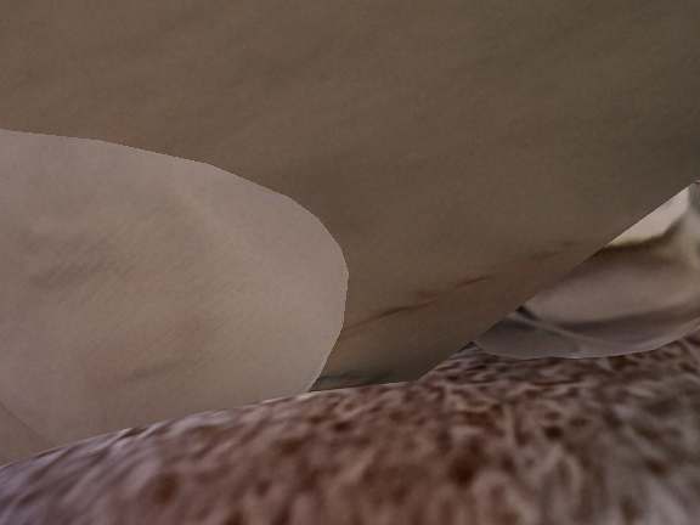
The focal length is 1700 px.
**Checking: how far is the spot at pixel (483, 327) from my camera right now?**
About 21.9 inches from the camera.

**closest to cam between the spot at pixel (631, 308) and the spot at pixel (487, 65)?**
It looks like the spot at pixel (487, 65) is nearer.

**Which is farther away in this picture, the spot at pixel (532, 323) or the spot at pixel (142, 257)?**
The spot at pixel (532, 323), I'd say.

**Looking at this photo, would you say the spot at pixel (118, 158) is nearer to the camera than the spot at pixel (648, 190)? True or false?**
true

